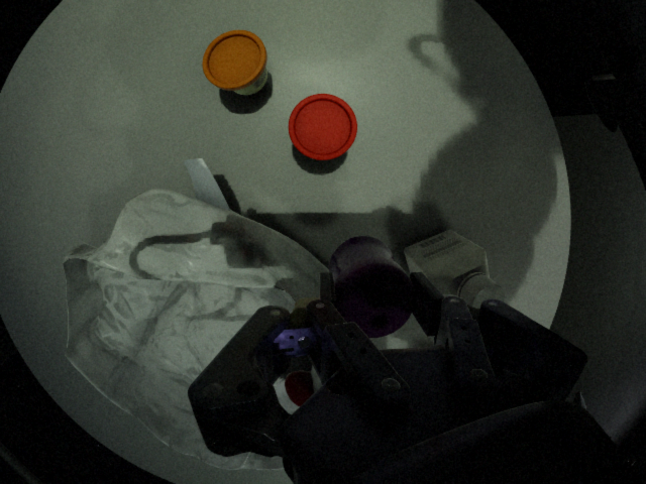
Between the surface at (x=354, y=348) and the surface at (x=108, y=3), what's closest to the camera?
Of the surface at (x=108, y=3) and the surface at (x=354, y=348), the one nearer the lens is the surface at (x=354, y=348).
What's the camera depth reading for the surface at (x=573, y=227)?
The range from the camera to the surface at (x=573, y=227) is 41.7 inches.
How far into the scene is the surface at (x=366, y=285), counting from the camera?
The distance between the camera and the surface at (x=366, y=285) comes out to 5.5 inches.
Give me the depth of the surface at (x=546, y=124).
The estimated depth of the surface at (x=546, y=124) from the camera is 9.8 inches.
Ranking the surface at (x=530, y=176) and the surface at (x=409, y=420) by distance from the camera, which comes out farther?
Between the surface at (x=530, y=176) and the surface at (x=409, y=420), the object deeper in the scene is the surface at (x=530, y=176).
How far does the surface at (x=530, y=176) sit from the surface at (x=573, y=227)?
The distance separating the surface at (x=573, y=227) and the surface at (x=530, y=176) is roughly 50.9 inches.
